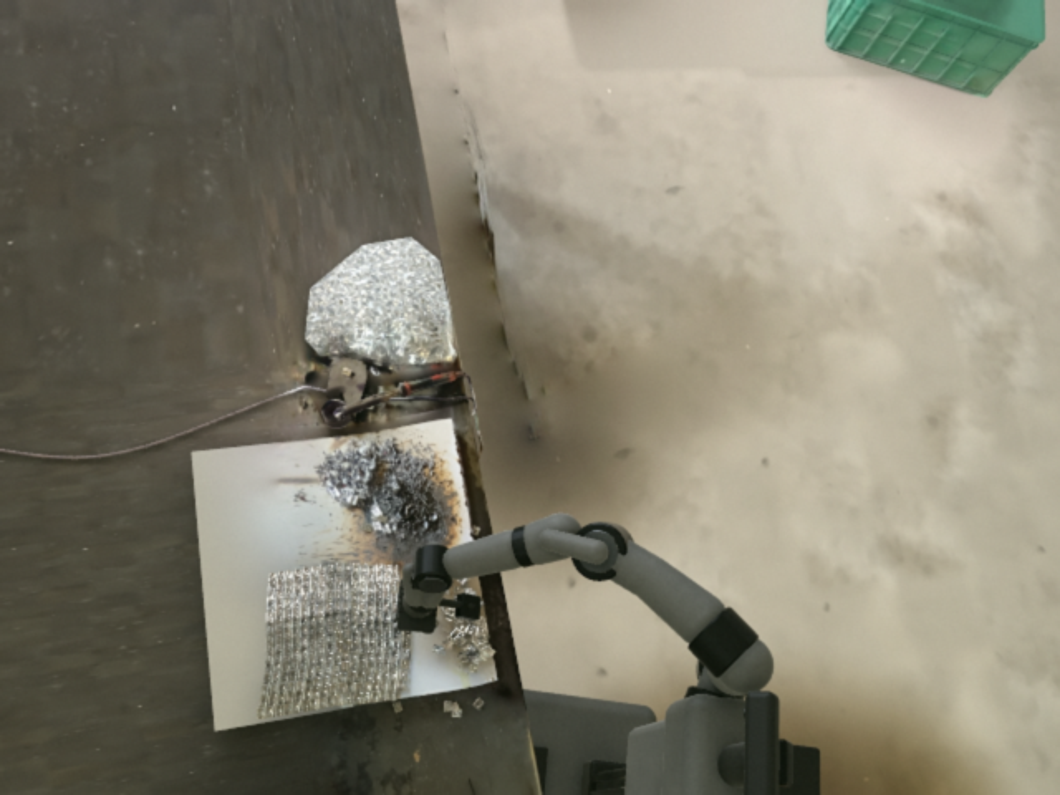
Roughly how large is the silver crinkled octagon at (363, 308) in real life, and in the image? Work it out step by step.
Actual size ≈ 29.3 cm
Endpoints: (306, 318), (446, 296)
Size in the image = √((446 − 306)² + (318 − 296)²) = 142 px
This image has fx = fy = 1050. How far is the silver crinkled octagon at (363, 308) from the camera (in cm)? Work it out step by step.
Depth = focal length × actual size ÷ size in the image = 1050 × 29.3 ÷ 142 = 216.7 cm
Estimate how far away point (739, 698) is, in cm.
160.4
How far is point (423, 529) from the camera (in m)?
2.002
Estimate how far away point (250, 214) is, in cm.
220.2
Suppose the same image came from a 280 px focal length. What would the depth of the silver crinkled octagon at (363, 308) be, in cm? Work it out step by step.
Depth = focal length × actual size ÷ size in the image = 280 × 29.3 ÷ 142 = 57.8 cm
